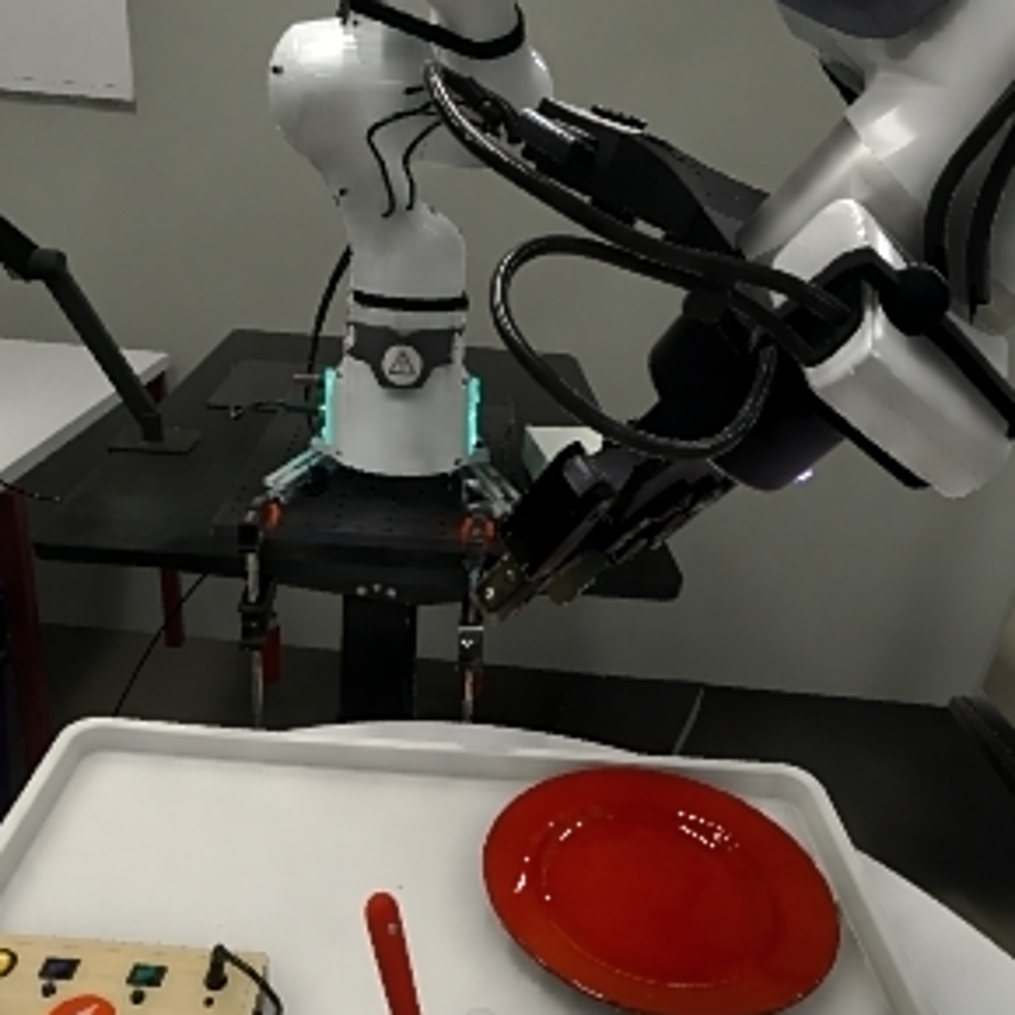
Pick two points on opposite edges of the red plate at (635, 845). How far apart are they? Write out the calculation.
Real span ≈ 25.5 cm
Edges: (487, 837), (835, 954)
Span in the image = √((835 - 487)² + (954 - 837)²) = 367 px
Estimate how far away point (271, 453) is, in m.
1.031
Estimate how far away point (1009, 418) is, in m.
0.266
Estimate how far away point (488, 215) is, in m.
1.872
